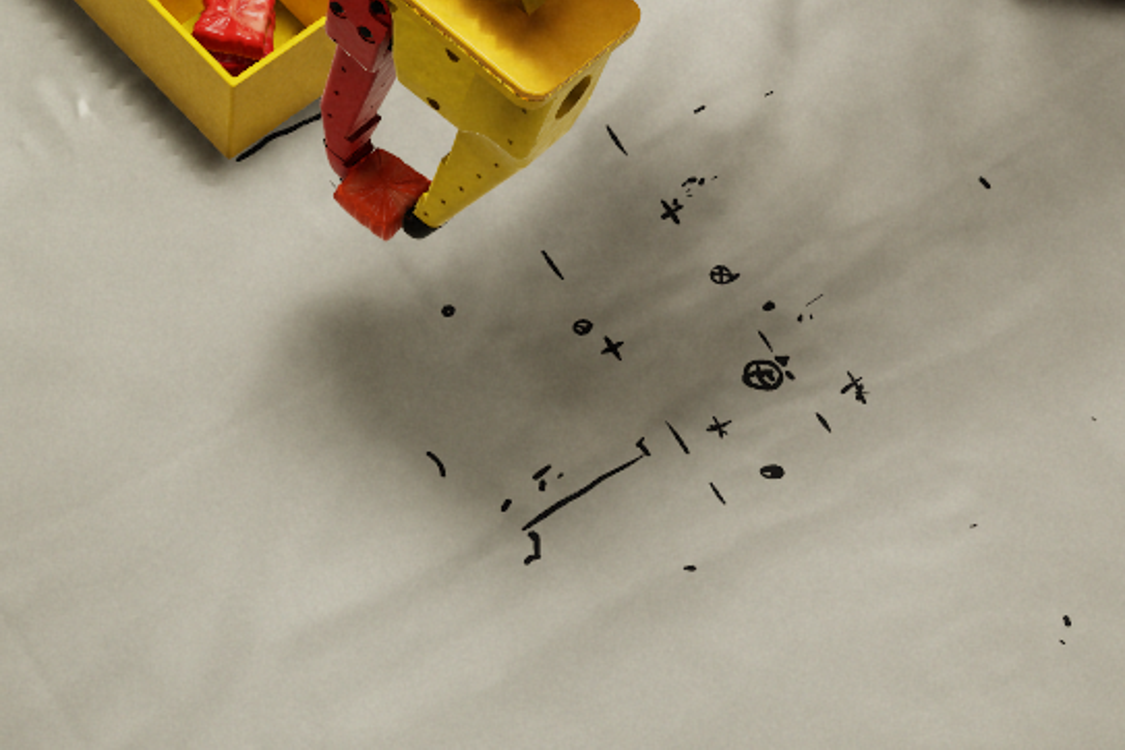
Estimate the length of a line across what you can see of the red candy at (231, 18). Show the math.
Real size: about 1.9 cm
Edges: (205, 12), (268, 27)
Size in pixels = sqrt((268 - 205)^2 + (27 - 12)^2) = 65 px
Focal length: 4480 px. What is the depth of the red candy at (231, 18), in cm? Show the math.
Depth = focal length * real size / size in pixels = 4480 * 1.9 / 65 = 131.0 cm
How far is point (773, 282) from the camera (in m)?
1.29
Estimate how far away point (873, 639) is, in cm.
124.0
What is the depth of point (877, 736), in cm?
122.6
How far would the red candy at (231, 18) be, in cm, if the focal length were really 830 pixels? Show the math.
Depth = focal length * real size / size in pixels = 830 * 1.9 / 65 = 24.3 cm
